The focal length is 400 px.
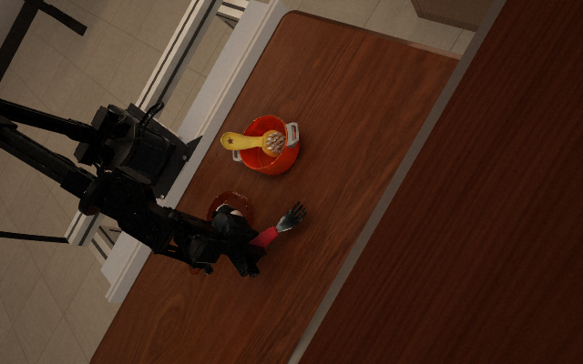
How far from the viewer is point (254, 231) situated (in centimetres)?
56.1

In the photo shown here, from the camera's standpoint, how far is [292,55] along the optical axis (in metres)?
0.66

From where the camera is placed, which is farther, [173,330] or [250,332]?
[173,330]

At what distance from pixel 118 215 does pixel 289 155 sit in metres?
0.26

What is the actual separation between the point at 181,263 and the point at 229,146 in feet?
0.74

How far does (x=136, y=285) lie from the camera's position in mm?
723

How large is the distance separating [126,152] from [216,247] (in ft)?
1.06

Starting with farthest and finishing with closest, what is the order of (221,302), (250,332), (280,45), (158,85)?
(158,85), (280,45), (221,302), (250,332)

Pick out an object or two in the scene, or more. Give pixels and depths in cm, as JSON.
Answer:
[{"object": "yellow brush", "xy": [271, 146], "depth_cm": 58.7}, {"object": "red handled fork", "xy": [281, 227], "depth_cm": 55.2}]

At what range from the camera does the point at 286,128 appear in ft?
1.89

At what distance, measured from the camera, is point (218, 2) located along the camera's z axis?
2.770 ft

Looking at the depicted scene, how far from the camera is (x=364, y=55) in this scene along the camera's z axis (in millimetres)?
585

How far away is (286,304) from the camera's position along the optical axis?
55.2cm

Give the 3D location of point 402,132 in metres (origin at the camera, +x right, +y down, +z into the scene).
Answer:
(0.145, -0.065, 0.525)

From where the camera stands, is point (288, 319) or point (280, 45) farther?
point (280, 45)

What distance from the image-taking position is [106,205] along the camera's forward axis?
40.3 centimetres

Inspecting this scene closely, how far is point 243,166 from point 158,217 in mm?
265

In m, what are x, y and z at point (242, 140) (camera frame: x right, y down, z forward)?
(-0.074, -0.063, 0.611)
